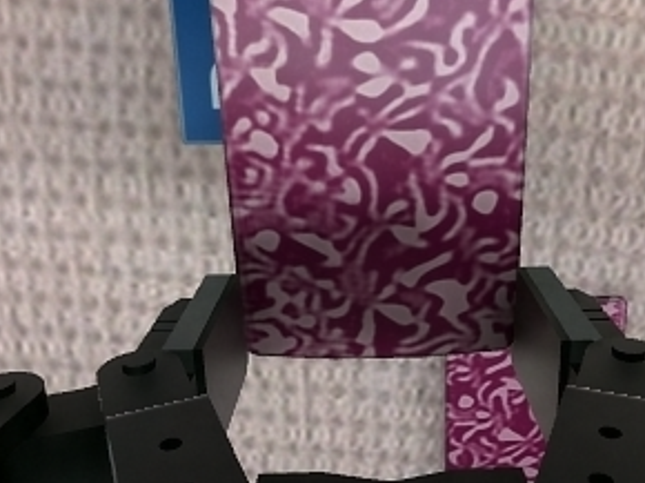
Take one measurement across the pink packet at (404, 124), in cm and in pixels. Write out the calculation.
True size ≈ 5.6 cm
Edges: (222, 129), (526, 122)
Apparent size = √((526 - 222)² + (129 - 122)²) = 304 px
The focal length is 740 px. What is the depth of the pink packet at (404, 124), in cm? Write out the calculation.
Depth = focal length · true size / apparent size = 740 · 5.6 / 304 = 13.6 cm
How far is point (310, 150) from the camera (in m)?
0.136
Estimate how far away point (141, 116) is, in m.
0.222
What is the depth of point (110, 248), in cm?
23.3
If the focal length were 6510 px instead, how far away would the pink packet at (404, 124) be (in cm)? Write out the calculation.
Depth = focal length · true size / apparent size = 6510 · 5.6 / 304 = 119.9 cm
